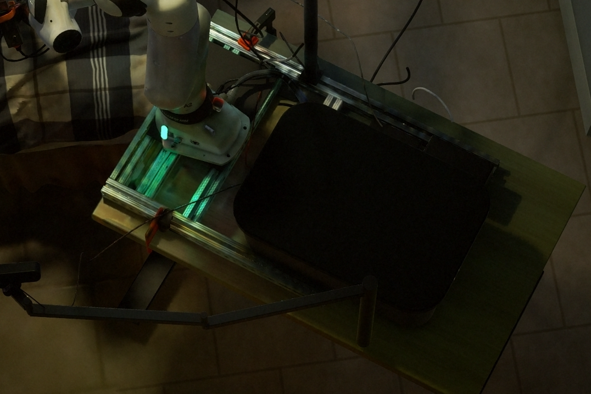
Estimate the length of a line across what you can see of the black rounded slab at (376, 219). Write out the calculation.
Real size ≈ 51.8 cm
Edges: (256, 158), (462, 263)
Size in pixels = √((462 - 256)² + (263 - 158)²) = 231 px
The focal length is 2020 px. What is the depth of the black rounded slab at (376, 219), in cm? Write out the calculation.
Depth = focal length · real size / size in pixels = 2020 · 51.8 / 231 = 453.0 cm
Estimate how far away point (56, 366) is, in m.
5.291
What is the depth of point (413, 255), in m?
4.426
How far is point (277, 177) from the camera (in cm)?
450.3
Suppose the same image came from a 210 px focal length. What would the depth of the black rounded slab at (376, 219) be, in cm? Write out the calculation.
Depth = focal length · real size / size in pixels = 210 · 51.8 / 231 = 47.1 cm
